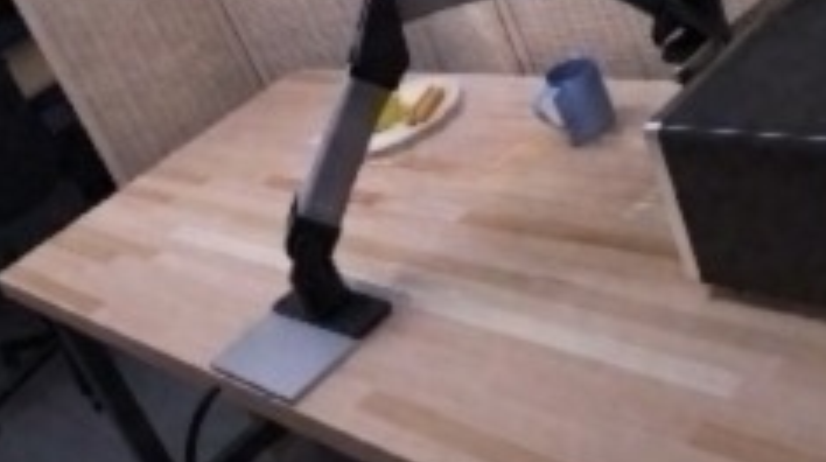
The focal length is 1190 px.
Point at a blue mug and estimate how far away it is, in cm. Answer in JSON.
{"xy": [572, 96], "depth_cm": 170.1}
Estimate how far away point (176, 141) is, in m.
2.471
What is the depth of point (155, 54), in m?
2.440
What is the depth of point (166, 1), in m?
2.456
